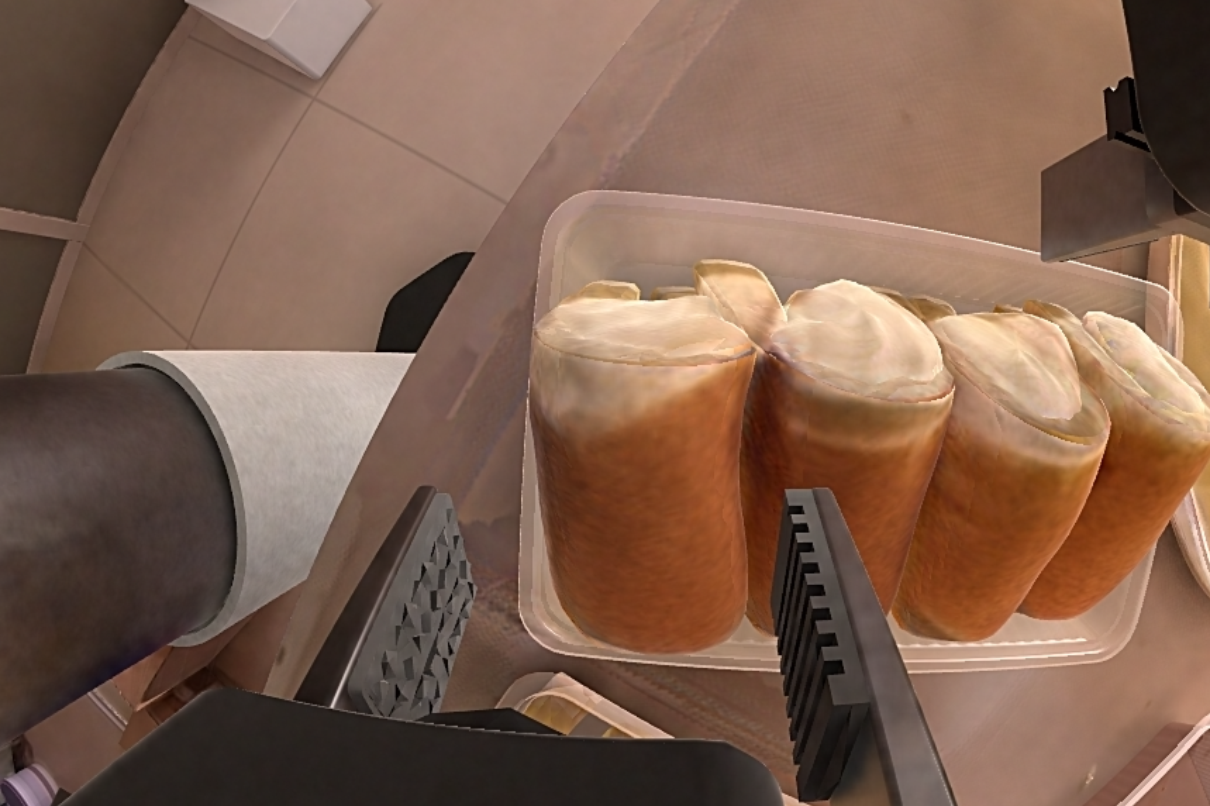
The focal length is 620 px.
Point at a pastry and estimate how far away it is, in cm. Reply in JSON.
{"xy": [606, 461], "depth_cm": 12.8}
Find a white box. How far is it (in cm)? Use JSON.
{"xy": [323, 4], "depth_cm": 87.9}
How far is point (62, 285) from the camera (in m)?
1.046
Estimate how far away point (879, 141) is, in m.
0.185
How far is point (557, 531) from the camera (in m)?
0.151
